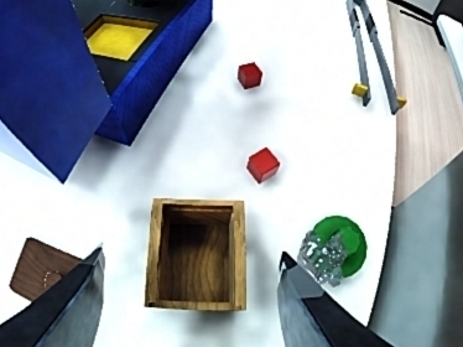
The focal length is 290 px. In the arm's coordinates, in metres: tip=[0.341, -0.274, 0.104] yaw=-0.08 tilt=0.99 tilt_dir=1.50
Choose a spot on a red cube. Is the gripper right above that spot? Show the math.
Red cube: at (259, 169)
Going straight down, the gripper lands at: (195, 276)
Error right in the image: about 0.037 m
Error up in the image: about 0.062 m
Image right, in the arm's axes = (cos(yaw), sin(yaw)) = (cos(-0.08), sin(-0.08)) = (0.997, -0.080)
Image up, in the arm's axes = (-sin(yaw), cos(yaw)) = (0.080, 0.997)
Move = error right * image right + error up * image up = 0.037 * (0.997, -0.080) + 0.062 * (0.080, 0.997) = (0.042, 0.059) m
New position = tip + move = (0.341, -0.274) + (0.042, 0.059) = (0.383, -0.215) m
Distance to move = sqrt(0.042^2 + 0.059^2) = 0.072 m
Lined up (within 0.02 m)? 0.072 >= 0.02, so no
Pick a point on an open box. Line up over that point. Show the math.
Open box: at (188, 255)
Going straight down, the gripper lands at: (195, 276)
Error right in the image: about -0.004 m
Error up in the image: about 0.012 m
Image right, in the arm's axes = (cos(yaw), sin(yaw)) = (cos(-0.08), sin(-0.08)) = (0.997, -0.080)
Image up, in the arm's axes = (-sin(yaw), cos(yaw)) = (0.080, 0.997)
Move = error right * image right + error up * image up = -0.004 * (0.997, -0.080) + 0.012 * (0.080, 0.997) = (-0.003, 0.012) m
New position = tip + move = (0.341, -0.274) + (-0.003, 0.012) = (0.338, -0.262) m
Distance to move = sqrt((-0.003)^2 + 0.012^2) = 0.012 m
Lined up to begin with (within 0.02 m)? 0.012 < 0.02, so yes
